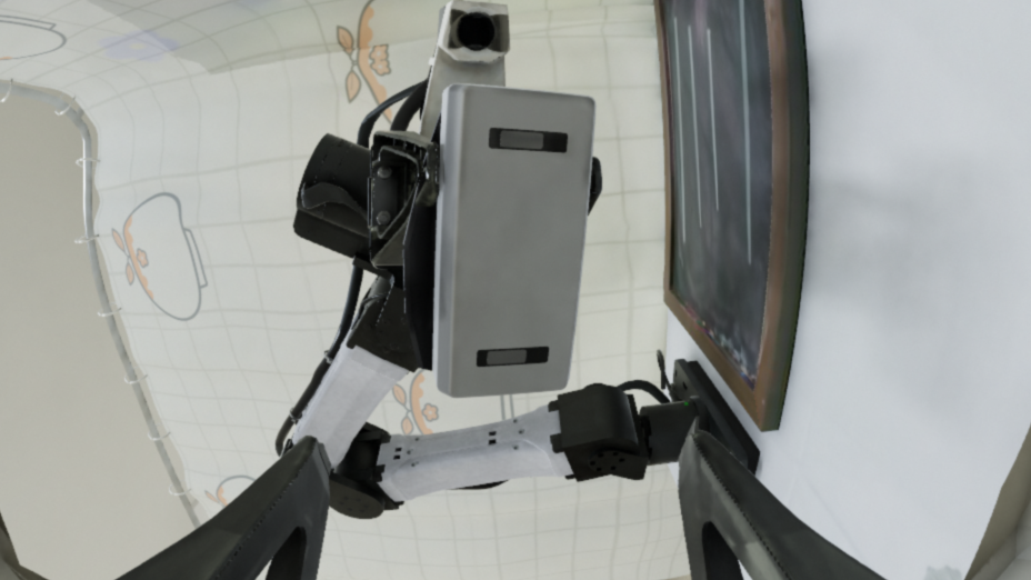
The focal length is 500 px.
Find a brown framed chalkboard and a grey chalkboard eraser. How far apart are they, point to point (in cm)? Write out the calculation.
Brown framed chalkboard: at (754, 223), depth ≈ 35.0 cm
Grey chalkboard eraser: at (489, 321), depth ≈ 16.8 cm
Difference across the image ≈ 20.8 cm
Depth difference = 35.0 − 16.8 = 18.2 cm
Total distance = √(difference across the image² + depth difference²) = √(20.8² + 18.2²) = 27.6 cm
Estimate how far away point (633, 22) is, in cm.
56.3
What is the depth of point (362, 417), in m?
0.41
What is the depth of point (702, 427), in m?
0.42
